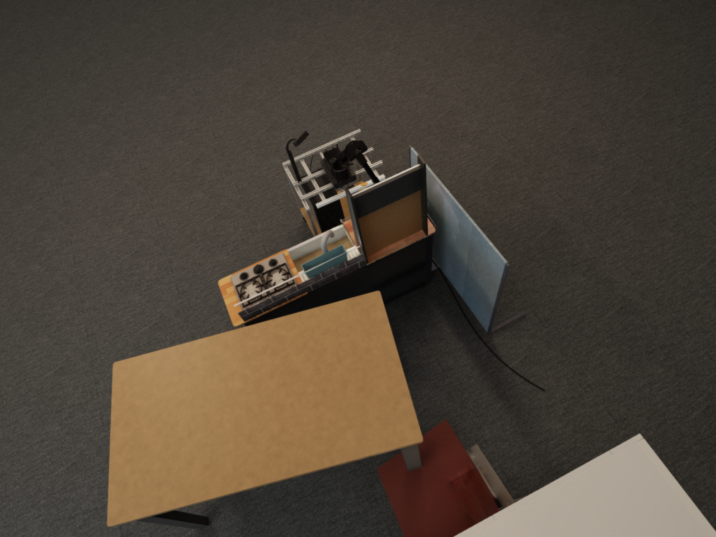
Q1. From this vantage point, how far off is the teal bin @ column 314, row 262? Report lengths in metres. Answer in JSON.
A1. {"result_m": 2.32}

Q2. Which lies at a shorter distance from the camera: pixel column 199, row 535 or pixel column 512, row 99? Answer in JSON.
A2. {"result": "pixel column 199, row 535"}

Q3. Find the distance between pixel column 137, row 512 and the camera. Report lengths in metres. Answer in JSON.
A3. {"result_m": 1.80}

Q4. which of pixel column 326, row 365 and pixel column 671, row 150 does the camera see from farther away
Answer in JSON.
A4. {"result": "pixel column 671, row 150"}

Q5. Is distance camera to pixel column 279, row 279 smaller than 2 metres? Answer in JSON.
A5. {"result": false}

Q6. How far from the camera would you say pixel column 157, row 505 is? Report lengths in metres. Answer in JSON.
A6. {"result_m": 1.80}

